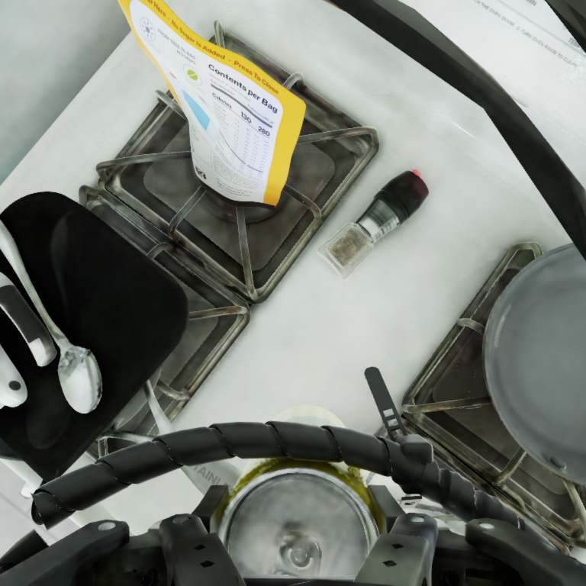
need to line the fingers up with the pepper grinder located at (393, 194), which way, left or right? right
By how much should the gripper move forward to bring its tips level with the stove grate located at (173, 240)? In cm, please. 28.8
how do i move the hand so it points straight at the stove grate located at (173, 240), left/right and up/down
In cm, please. left 13.0, up 16.7
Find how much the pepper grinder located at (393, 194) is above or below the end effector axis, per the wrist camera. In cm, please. up 20.3
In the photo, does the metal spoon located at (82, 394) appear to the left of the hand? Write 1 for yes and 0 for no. 1
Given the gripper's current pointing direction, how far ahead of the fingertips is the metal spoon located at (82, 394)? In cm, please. 16.5
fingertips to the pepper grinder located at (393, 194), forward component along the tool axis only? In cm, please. 24.6
